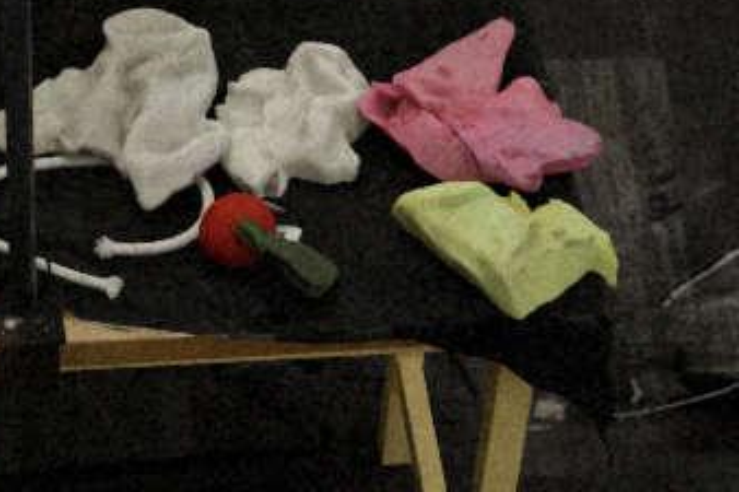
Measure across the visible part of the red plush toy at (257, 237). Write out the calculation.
Physical size ≈ 14.7 cm
Edge pixels: (201, 216), (336, 266)
Size in the image = sqrt((336 - 201)^2 + (266 - 216)^2) = 144 px
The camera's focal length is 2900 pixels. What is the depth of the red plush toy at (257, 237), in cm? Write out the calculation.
Depth = focal length * physical size / size in the image = 2900 * 14.7 / 144 = 296.0 cm
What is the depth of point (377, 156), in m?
3.117
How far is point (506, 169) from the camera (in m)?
3.054
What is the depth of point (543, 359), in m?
2.987
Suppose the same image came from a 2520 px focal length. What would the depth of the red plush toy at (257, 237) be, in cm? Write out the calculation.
Depth = focal length * physical size / size in the image = 2520 * 14.7 / 144 = 257.2 cm
